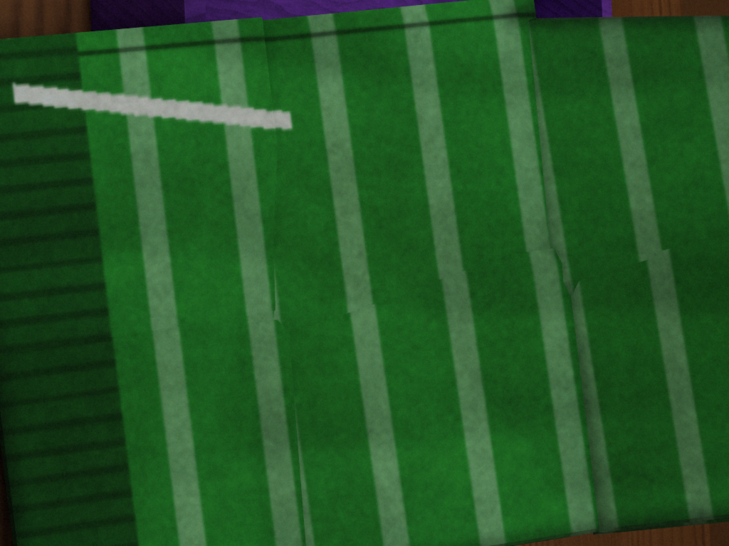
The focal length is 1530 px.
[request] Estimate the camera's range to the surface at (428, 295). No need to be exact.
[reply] It's 42 centimetres away.
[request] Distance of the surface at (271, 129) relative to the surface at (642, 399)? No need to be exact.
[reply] Best guess: 13 centimetres.
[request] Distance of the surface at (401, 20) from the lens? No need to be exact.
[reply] It's roughly 43 centimetres from the lens.
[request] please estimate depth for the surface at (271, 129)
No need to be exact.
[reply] It's 42 centimetres away.
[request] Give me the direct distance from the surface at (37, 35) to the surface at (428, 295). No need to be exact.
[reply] About 13 centimetres, straight-line.
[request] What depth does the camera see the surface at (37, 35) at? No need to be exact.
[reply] Maybe 43 centimetres.
